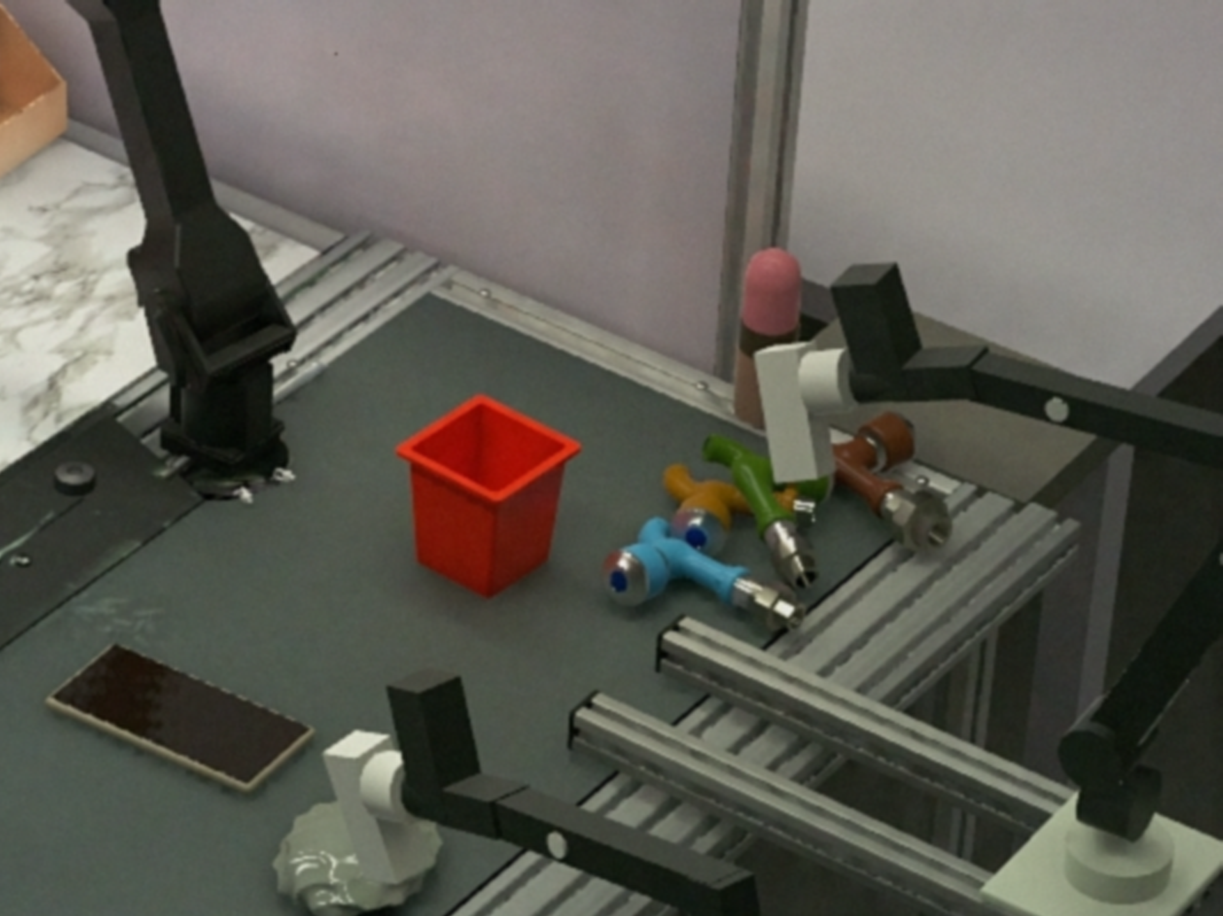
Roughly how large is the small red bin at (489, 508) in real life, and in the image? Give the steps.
Physical size ≈ 11.9 cm
Edge pixels: (438, 571), (517, 413)
Size in the image = √((517 - 438)² + (571 - 413)²) = 177 px
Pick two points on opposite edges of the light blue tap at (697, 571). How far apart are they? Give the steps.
Physical size ≈ 12.4 cm
Edge pixels: (608, 556), (791, 588)
Size in the image = √((791 - 608)² + (588 - 556)²) = 186 px
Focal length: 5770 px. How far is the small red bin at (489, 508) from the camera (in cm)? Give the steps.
Distance from the camera = focal length · physical size / size in the image = 5770 · 11.9 / 177 = 387.9 cm
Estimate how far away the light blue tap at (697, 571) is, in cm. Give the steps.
Distance from the camera = focal length · physical size / size in the image = 5770 · 12.4 / 186 = 384.7 cm
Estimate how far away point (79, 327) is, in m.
4.125
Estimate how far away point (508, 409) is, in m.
3.897
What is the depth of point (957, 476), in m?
4.020
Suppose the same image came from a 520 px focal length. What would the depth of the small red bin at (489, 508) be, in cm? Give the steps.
Distance from the camera = focal length · physical size / size in the image = 520 · 11.9 / 177 = 35.0 cm
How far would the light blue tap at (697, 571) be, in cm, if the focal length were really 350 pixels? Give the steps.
Distance from the camera = focal length · physical size / size in the image = 350 · 12.4 / 186 = 23.3 cm
